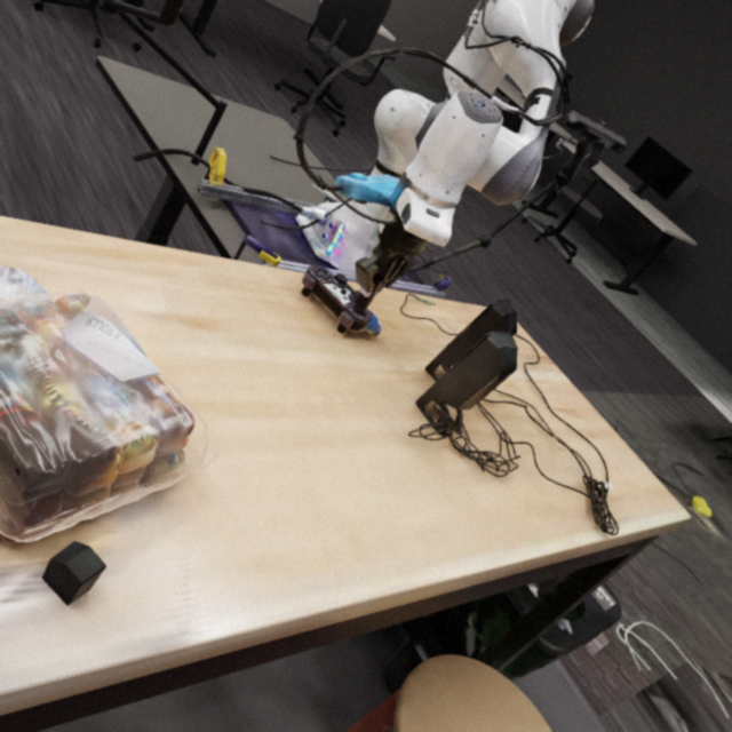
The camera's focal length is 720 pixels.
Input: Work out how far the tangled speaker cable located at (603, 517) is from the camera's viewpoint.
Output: About 114.6 cm
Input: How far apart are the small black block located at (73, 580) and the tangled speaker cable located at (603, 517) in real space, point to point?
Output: About 85.0 cm
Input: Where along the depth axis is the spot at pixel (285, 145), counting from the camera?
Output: About 204.9 cm
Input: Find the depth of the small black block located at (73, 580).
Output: About 54.8 cm
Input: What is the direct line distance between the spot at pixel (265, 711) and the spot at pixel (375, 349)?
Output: About 101.6 cm
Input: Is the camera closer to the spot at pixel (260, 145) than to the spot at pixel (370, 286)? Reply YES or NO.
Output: NO
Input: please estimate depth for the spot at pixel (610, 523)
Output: About 111.8 cm
